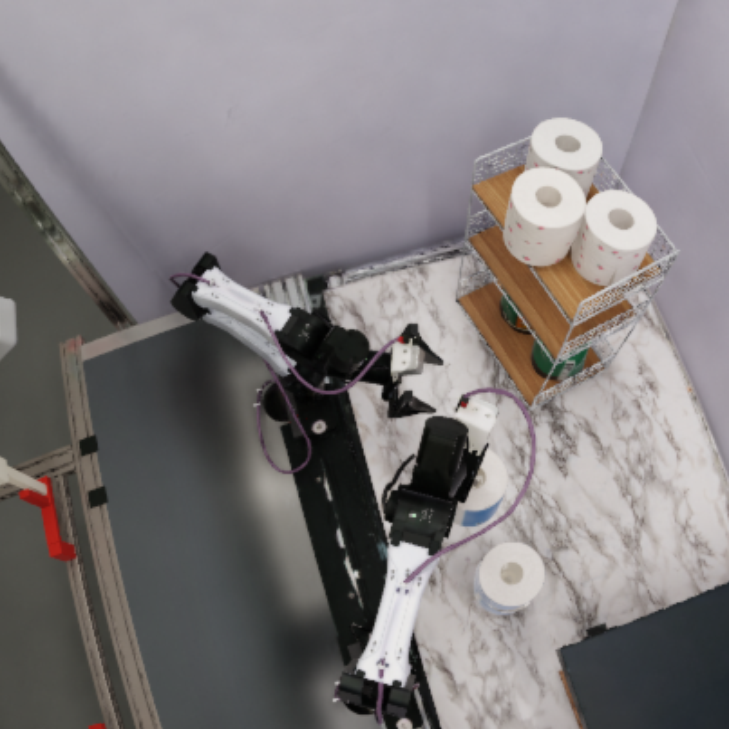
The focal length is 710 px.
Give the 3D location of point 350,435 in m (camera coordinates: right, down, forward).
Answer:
(-0.030, 0.145, 1.470)

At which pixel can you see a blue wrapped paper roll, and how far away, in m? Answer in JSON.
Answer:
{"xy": [492, 585], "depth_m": 1.119}

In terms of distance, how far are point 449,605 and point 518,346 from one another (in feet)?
1.83

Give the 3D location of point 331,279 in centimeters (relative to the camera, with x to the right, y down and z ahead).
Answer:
(-7.5, -19.3, 161.9)

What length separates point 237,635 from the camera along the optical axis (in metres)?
1.32

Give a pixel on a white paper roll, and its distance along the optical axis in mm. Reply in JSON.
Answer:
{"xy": [621, 217], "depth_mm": 1024}

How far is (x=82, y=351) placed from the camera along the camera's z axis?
1.60m

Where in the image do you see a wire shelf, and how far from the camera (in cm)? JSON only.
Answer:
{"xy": [563, 297], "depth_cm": 107.7}

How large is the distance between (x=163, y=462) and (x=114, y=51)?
845 mm

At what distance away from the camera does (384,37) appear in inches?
42.02

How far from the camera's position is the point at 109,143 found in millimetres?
1112

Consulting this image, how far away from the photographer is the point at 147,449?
1.49 metres

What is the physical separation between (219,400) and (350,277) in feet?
1.31

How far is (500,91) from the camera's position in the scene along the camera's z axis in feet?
4.05

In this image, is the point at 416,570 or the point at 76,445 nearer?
the point at 416,570

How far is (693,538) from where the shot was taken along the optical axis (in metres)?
1.30

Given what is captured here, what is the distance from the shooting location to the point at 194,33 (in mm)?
970

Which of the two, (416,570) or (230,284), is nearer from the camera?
(416,570)

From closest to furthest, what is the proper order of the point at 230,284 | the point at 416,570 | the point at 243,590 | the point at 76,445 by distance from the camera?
the point at 416,570 < the point at 230,284 < the point at 243,590 < the point at 76,445

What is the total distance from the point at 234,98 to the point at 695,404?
1.11m
